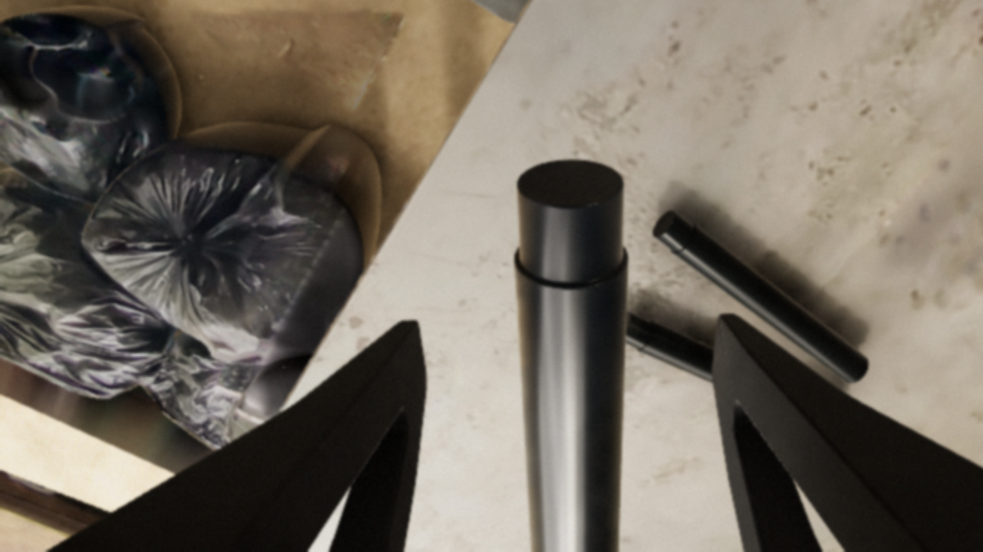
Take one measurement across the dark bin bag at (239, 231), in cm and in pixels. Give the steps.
Real size: about 34.2 cm
Edge pixels: (170, 323), (318, 129)
Apparent size = sqrt((318 - 170)^2 + (323 - 129)^2) = 244 px
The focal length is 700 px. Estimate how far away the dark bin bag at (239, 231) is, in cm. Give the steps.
Depth = focal length * real size / apparent size = 700 * 34.2 / 244 = 98.1 cm
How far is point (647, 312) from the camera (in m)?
0.363
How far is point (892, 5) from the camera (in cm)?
28.7
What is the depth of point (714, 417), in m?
0.398
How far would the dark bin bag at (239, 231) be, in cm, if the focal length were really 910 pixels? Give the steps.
Depth = focal length * real size / apparent size = 910 * 34.2 / 244 = 127.5 cm
